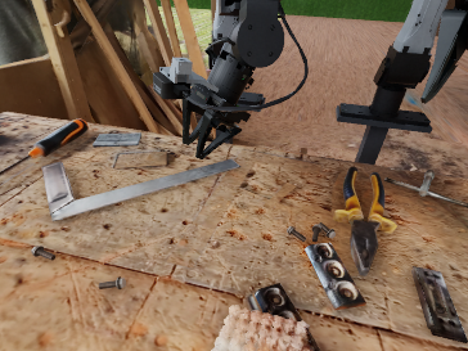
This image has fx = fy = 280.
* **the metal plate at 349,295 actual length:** 8 cm
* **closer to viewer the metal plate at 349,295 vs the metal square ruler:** the metal plate
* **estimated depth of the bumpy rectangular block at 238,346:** 23 cm
